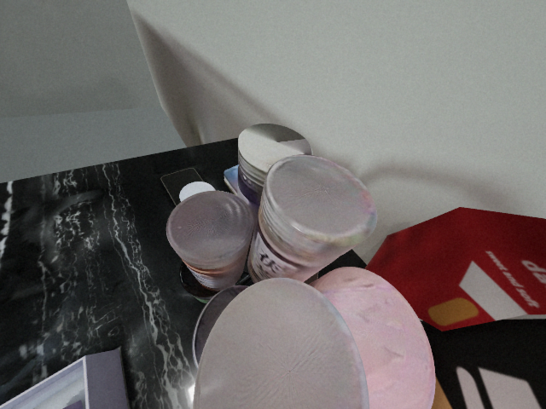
**How far away from the viewer does the reddish brown jar @ [212, 235] sit? (Unit: centimetres) No need to be exact.**
roughly 11cm

**How far from the camera would you say point [52, 381] is? (Unit: centimetres) No need to be exact.**
roughly 15cm

**More than 6cm between the camera and point [403, 333]? True or false?**
true

